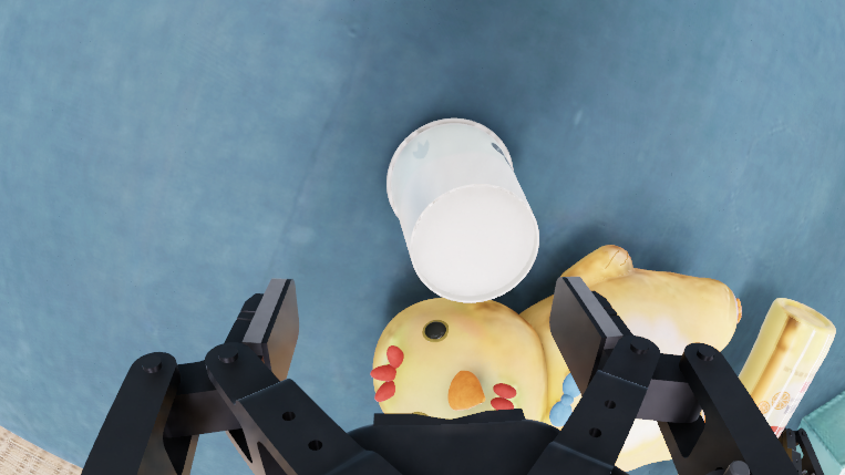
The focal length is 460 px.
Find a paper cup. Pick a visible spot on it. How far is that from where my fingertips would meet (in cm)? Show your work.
Where the fingertips would meet: at (426, 294), depth ≈ 15.3 cm
Paper cup: at (450, 221), depth ≈ 18.0 cm
Forward = object depth − fingertip depth = 18.0 − 15.3 = 2.7 cm
Right of the fingertips ≈ 1.1 cm
Down from the fingertips ≈ -2.4 cm
Total distance = √(forward² + right² + down²) = √(2.7² + 1.1² + (-2.4)²) = 3.8 cm
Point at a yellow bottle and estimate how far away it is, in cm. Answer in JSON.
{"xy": [789, 367], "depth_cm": 21.8}
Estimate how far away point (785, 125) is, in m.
0.241
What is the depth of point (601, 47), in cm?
22.9
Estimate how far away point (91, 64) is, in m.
0.230
